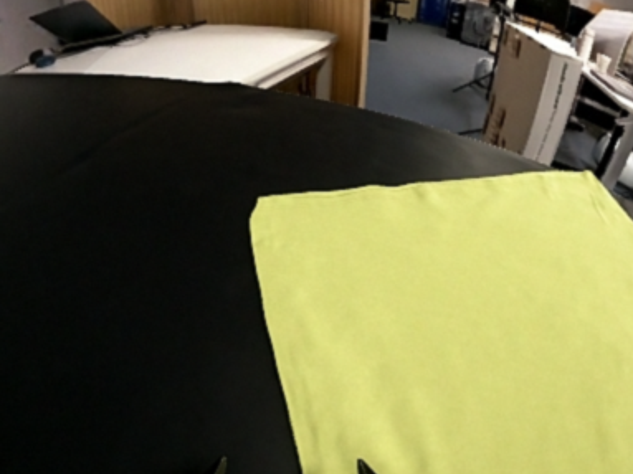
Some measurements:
Point (290,223) is less than 60 cm from camera, true?
A) No
B) Yes
-> B
Point (71,413) is less than 8 cm from camera, true?
A) Yes
B) No
-> B
Point (594,281) is less than 37 cm from camera, true?
A) Yes
B) No
-> A
Point (379,276) is less than 20 cm from camera, true?
A) No
B) Yes
-> A
